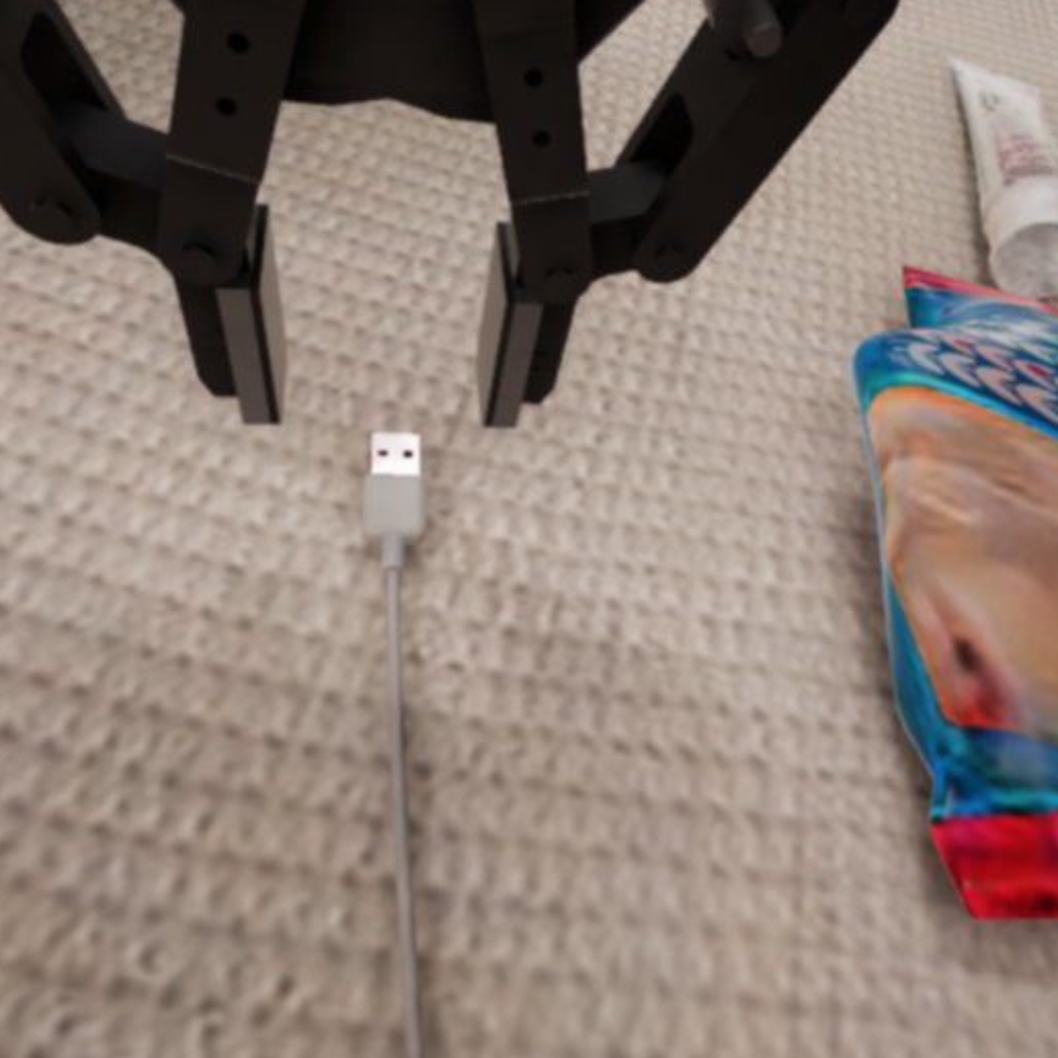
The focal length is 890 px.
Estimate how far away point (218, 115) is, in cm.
11.4
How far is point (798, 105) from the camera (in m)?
0.132
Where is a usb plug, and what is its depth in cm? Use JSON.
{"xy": [390, 511], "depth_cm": 20.8}
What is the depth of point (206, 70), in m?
0.110
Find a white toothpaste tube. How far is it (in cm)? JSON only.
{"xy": [997, 121], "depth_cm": 36.6}
